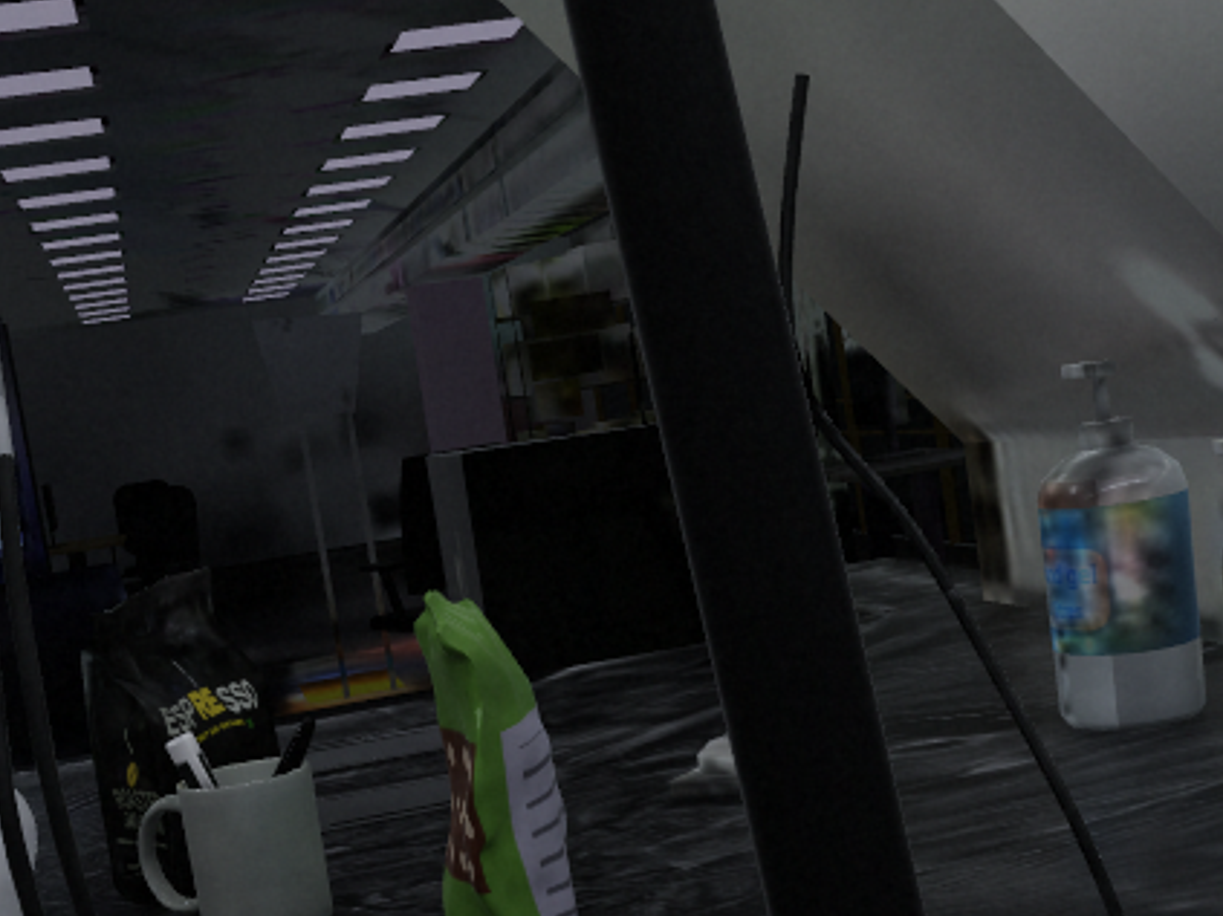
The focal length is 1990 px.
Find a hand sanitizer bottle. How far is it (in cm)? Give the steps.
Location: (1100, 541)
Edge pixels: (1099, 361), (1135, 728)
Span in the image = sqrt((1135 - 1099)^2 + (728 - 361)^2) = 369 px
Actual span: about 25.7 cm
Depth = focal length * actual span / span in the image = 1990 * 25.7 / 369 = 138.6 cm
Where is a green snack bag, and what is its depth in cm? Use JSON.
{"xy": [478, 723], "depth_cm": 99.5}
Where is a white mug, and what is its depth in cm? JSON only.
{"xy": [247, 876], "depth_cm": 118.3}
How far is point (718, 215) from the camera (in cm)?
39.6
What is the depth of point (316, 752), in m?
1.831
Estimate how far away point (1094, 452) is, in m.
1.394
